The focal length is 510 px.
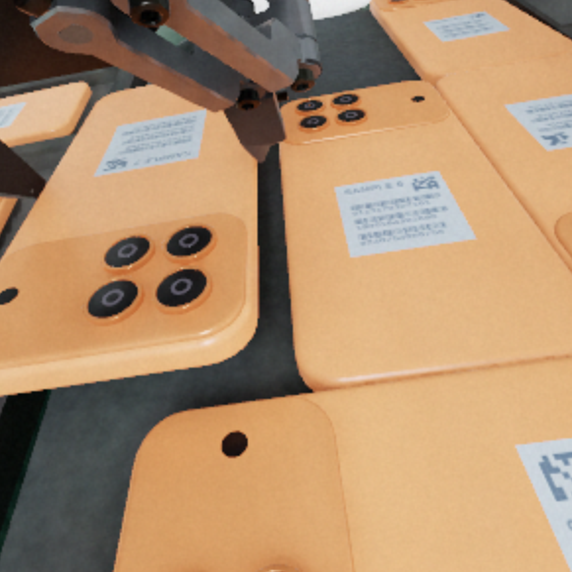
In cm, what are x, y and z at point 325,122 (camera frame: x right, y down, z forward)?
(1.7, -7.2, 21.4)

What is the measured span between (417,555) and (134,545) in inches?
2.09

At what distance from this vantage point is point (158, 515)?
0.361ft

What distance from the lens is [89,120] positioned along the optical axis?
0.692 feet

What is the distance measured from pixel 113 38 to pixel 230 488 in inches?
3.48

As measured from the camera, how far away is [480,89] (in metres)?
0.22

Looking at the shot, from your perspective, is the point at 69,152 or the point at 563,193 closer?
the point at 563,193

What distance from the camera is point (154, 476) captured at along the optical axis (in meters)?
0.12

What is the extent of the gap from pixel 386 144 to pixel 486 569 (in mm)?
147

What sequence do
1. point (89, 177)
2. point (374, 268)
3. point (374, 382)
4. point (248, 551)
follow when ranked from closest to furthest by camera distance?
point (248, 551), point (374, 382), point (374, 268), point (89, 177)

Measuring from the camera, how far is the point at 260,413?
0.12 metres

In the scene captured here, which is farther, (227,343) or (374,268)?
(374,268)

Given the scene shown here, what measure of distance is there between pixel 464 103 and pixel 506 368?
0.14 meters

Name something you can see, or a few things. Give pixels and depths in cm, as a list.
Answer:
- phone (128, 276): 12.7 cm

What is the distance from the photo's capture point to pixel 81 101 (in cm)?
33.0

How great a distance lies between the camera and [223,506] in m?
0.11

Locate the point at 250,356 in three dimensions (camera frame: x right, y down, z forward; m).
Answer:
(-0.010, 0.019, 0.147)

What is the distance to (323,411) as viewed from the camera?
12.0 cm
